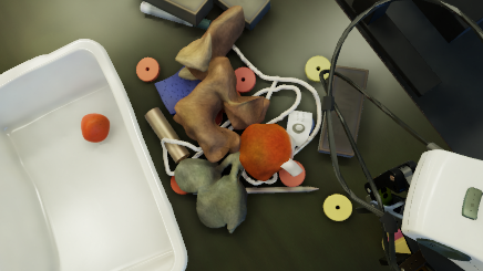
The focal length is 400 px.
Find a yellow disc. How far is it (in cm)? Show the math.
Position in the image: (329, 201)
Opposite edges: (323, 207), (352, 207)
Size in the image = 352 - 323 = 29 px
Real size: about 4.0 cm
Depth = focal length * real size / size in the image = 400 * 4.0 / 29 = 55.2 cm
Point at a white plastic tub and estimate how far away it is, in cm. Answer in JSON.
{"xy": [115, 238], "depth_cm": 63.8}
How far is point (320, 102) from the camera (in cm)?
60.7
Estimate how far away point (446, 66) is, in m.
1.266
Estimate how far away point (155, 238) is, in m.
0.627
